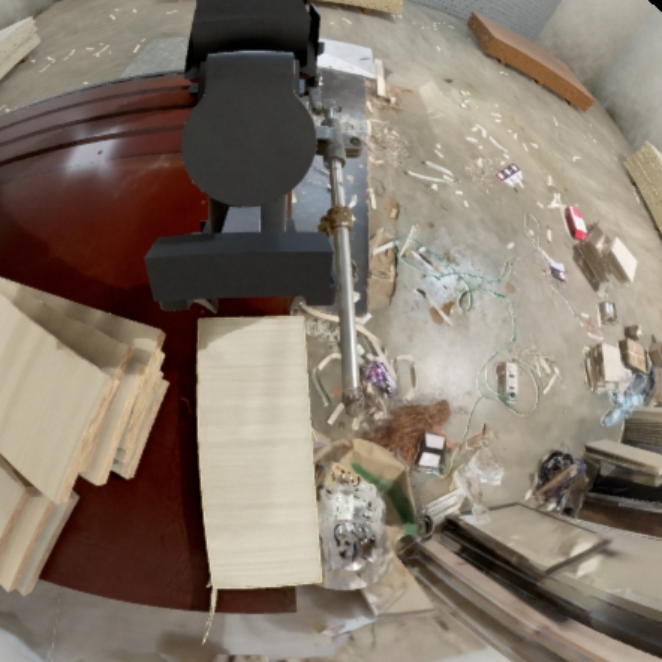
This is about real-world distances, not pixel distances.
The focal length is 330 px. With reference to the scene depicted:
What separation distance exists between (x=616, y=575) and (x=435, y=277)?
1.438 m

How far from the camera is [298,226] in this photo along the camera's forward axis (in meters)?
1.472

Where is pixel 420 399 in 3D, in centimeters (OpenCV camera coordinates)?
(38.7, 29.1, 137.7)

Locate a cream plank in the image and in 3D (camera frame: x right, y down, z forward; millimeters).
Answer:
[53, 423], at (-204, 65, 176)

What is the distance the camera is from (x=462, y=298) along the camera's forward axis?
1.567 metres

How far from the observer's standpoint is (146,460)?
285 millimetres

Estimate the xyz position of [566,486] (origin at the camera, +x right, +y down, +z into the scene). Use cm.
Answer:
(123.6, 77.7, 128.1)

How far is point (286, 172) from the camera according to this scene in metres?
0.131

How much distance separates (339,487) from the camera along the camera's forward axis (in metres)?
0.656

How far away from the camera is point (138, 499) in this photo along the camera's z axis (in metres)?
0.270

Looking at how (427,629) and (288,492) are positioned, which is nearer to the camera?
(288,492)

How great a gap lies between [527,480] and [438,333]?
91.4 centimetres

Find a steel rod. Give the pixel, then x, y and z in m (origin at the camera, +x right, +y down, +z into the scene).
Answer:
[345, 261], at (0.020, -0.097, 0.455)

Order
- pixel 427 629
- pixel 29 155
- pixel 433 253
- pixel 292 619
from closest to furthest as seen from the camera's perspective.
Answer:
pixel 29 155 → pixel 427 629 → pixel 292 619 → pixel 433 253

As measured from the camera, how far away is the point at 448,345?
1.478m

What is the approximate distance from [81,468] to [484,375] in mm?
1597

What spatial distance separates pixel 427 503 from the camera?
4.059ft

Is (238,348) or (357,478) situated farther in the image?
(357,478)

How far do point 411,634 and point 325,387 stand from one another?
0.941 metres
